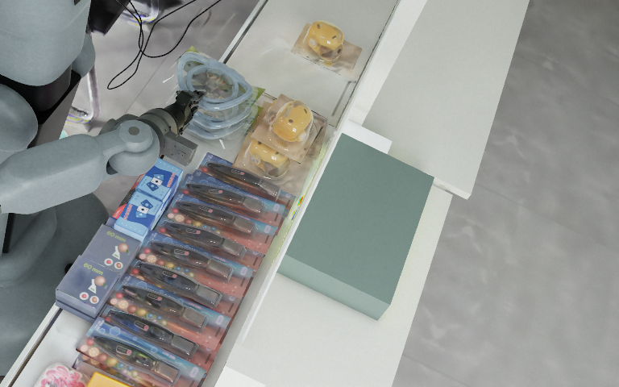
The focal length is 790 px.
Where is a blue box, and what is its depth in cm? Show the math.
Pixel: (139, 205)
Edges: (125, 207), (153, 223)
Span in the image = √((153 − 125)² + (223 − 207)²) = 32 px
True span ≈ 6.2 cm
Distance from the camera = focal length × true span / span in the image = 790 × 6.2 / 32 = 153.1 cm
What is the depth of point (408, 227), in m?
1.699
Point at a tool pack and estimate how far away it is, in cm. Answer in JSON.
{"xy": [139, 330], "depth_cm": 140.2}
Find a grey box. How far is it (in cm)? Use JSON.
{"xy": [88, 312], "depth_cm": 141.4}
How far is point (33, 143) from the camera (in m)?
1.537
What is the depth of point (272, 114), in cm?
176.0
